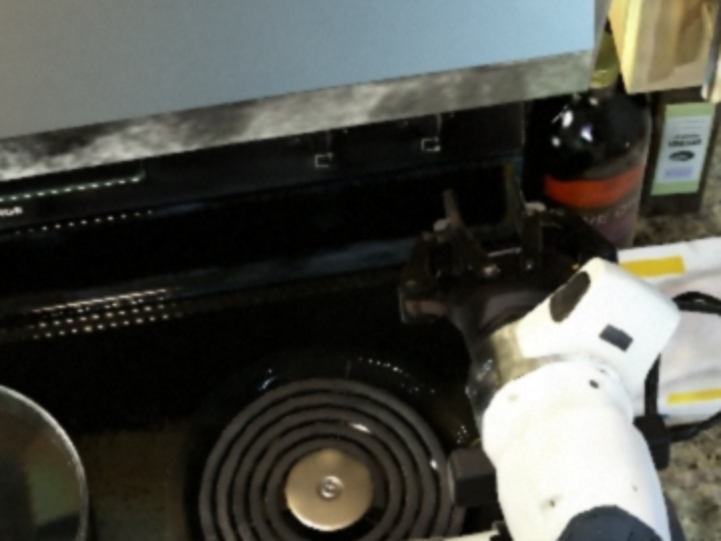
Q: Range to the surface at (13, 250), in cm? Digits only.
A: 186
Q: Quick one: the surface at (452, 31) or the surface at (408, 435), which is farther out from the camera?
A: surface at (408, 435)
Q: Assess if the surface at (197, 312) is at a larger distance from the camera than the surface at (579, 320). Return a boolean.
A: true
Q: What's the camera's distance to the surface at (360, 300), in cm? Digits only.
A: 192
Q: What distance is the surface at (101, 487) from the camera at, in cm? Digits only.
A: 186
